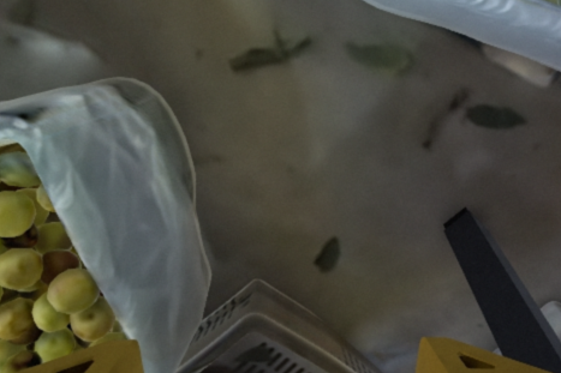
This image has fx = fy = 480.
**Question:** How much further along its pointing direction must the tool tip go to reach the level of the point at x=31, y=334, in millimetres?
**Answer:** Approx. 269 millimetres

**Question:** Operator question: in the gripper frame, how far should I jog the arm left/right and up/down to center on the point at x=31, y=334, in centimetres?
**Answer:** Left 24.0 centimetres / down 25.6 centimetres

